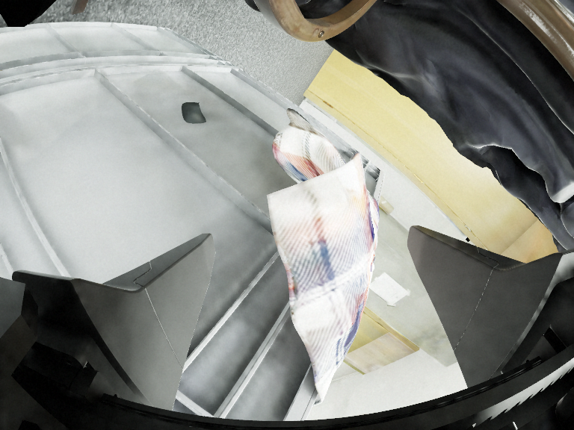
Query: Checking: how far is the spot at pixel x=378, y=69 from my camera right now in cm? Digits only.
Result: 32.2
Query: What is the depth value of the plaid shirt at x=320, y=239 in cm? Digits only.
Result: 12.3
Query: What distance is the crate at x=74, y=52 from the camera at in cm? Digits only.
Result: 24.3
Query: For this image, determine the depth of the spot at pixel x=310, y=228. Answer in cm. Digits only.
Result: 12.1
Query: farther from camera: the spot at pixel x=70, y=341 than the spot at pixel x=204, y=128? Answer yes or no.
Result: No.
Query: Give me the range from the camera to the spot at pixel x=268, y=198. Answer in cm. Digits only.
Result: 11.9
